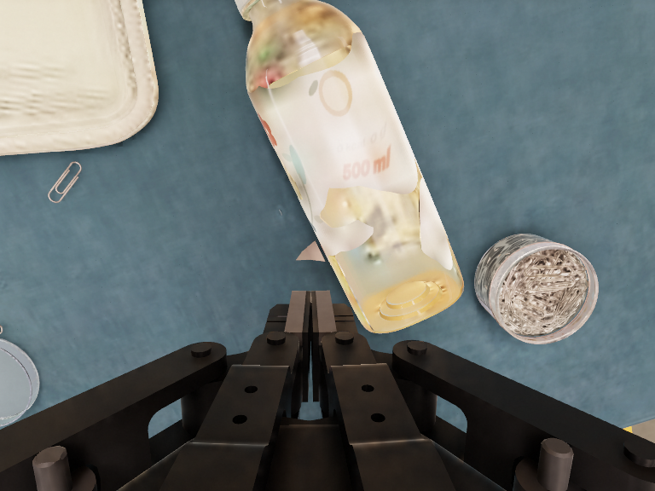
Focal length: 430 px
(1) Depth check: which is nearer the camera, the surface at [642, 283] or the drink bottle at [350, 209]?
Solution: The drink bottle at [350, 209]
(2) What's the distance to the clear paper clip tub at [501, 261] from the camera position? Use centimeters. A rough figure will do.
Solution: 25 centimeters
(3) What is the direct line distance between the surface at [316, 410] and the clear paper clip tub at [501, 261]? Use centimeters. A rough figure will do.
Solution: 16 centimeters
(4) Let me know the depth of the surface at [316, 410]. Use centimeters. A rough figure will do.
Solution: 29 centimeters
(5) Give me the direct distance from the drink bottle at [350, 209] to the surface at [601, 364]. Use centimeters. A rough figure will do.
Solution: 22 centimeters
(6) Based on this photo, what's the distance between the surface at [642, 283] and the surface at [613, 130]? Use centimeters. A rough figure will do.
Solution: 10 centimeters
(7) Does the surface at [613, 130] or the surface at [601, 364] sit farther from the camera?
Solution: The surface at [601, 364]
